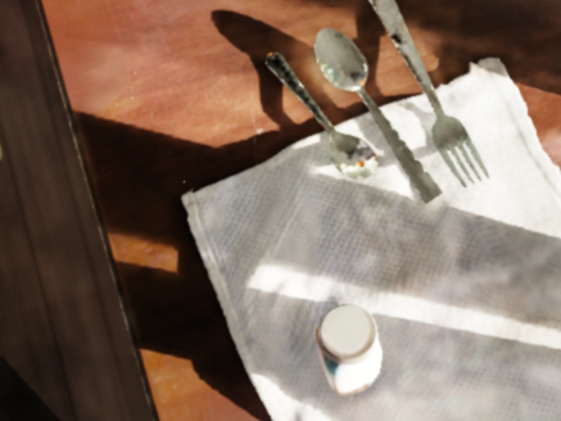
Estimate the real-world distance between the small spoon at <351, 161> and the fork at <447, 139>.
Close to 0.08 m.
the camera and the fork at <447, 139> more than 0.85 m apart? True or false?
True.
distance camera the white cloth at <538, 290>
1.91 m.
Looking at this photo, would you say the spot at <95, 193> is nearer to the camera than the spot at <86, 253>? True or false?
True.
Of the spot at <17, 325> and the spot at <288, 244>, which has the smaller depth?
The nearer one is the spot at <288, 244>.
How far apart, point to point, are the white cloth at <538, 290> and the spot at <171, 173>?
0.29 m or so.
Let me know the depth of the small spoon at <351, 161>.
I'd estimate 1.94 m.
What's the camera depth reading for the spot at <31, 19>?
Estimated at 2.82 m.
